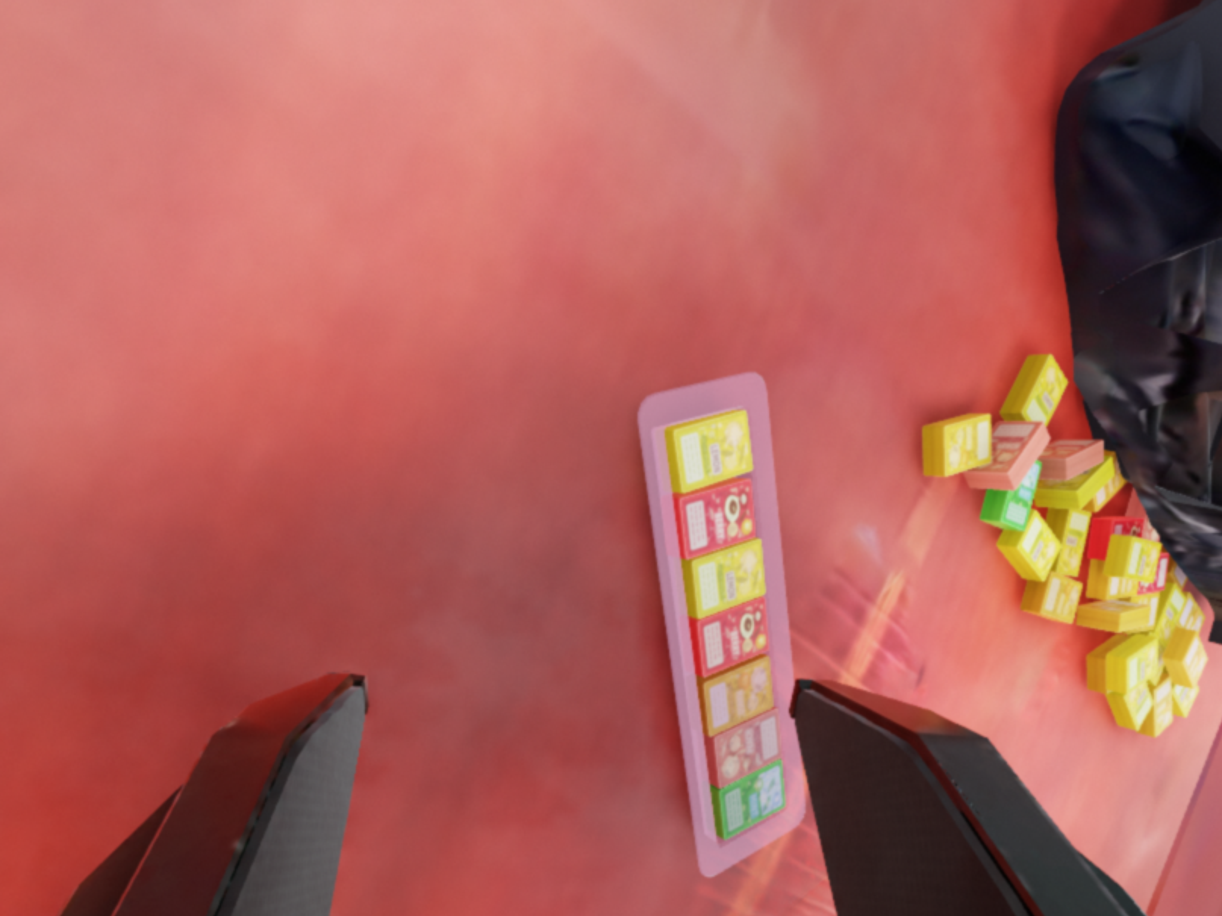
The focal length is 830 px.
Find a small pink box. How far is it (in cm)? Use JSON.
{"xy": [1018, 444], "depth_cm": 27.5}
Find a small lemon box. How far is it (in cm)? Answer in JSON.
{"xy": [1041, 382], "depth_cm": 28.5}
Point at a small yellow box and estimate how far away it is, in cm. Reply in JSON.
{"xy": [939, 445], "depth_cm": 26.4}
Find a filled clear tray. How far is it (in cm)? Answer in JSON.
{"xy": [744, 697], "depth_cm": 23.2}
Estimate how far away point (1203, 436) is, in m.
0.319
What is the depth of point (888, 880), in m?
0.080
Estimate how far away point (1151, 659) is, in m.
0.341
